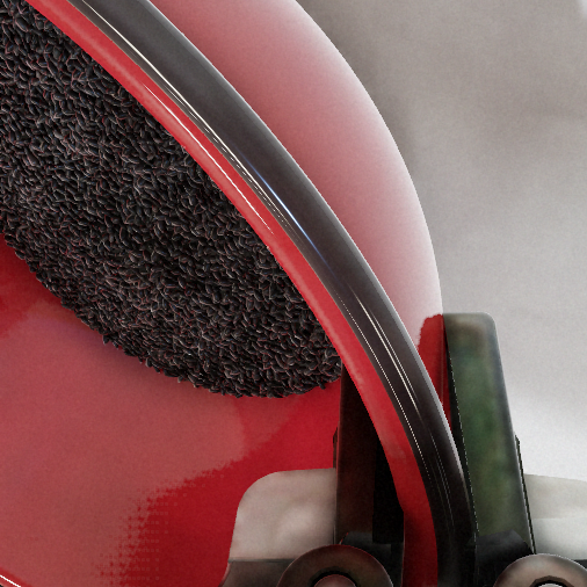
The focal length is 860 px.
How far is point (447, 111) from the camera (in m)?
0.137
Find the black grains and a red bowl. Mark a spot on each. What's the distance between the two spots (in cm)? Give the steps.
Black grains: pixel (96, 214), depth ≈ 16.2 cm
Red bowl: pixel (323, 125), depth ≈ 8.9 cm
Offset across the image ≈ 4.7 cm
Depth offset = 16.2 - 8.9 = 7.3 cm
Distance = sqrt(offset across the image^2 + depth offset^2) = sqrt(4.7^2 + 7.3^2) = 8.7 cm
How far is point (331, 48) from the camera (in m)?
0.104
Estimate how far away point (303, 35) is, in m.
0.097
